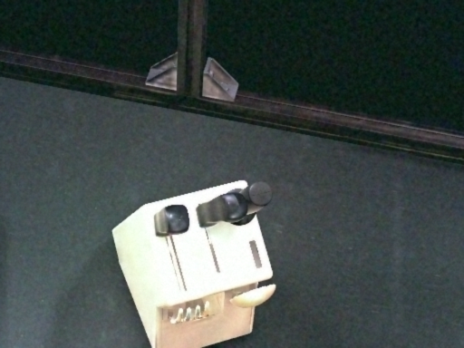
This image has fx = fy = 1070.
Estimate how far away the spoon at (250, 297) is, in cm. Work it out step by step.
Real size ≈ 2.7 cm
Edge pixels: (230, 301), (272, 294)
Size in the image = √((272 - 230)² + (301 - 294)²) = 43 px
Distance from the camera = focal length · real size / size in the image = 1070 · 2.7 / 43 = 67.2 cm
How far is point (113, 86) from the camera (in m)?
0.901
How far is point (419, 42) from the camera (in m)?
0.832
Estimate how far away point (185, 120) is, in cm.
89.9
